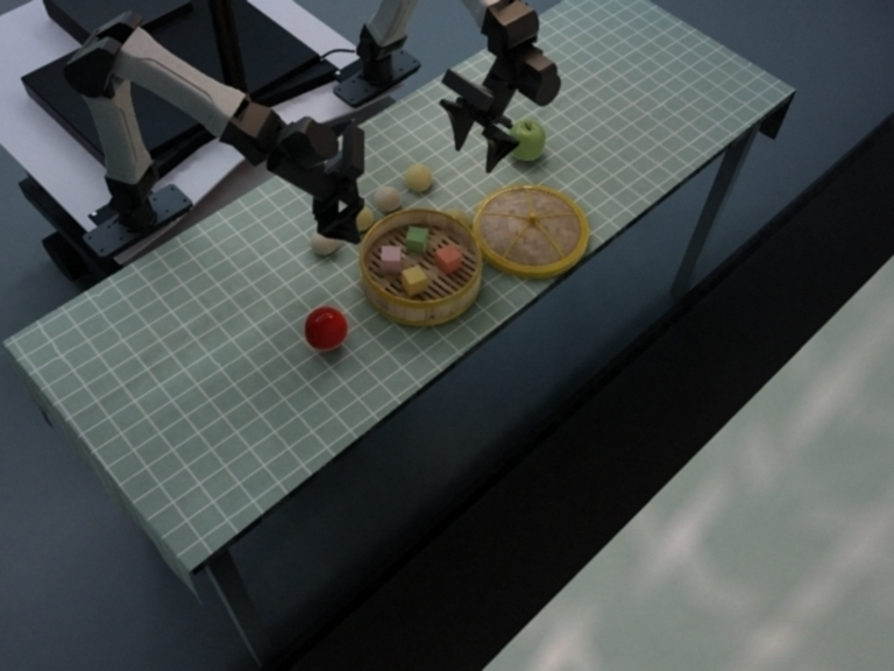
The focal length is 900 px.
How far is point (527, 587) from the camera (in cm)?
209.2
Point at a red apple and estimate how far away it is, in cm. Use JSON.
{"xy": [328, 332], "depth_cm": 148.9}
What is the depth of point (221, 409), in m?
1.477
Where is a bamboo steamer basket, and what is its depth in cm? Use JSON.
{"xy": [467, 240], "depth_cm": 165.7}
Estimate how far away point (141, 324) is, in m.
1.565
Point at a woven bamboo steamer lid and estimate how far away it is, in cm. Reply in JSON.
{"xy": [536, 224], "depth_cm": 167.5}
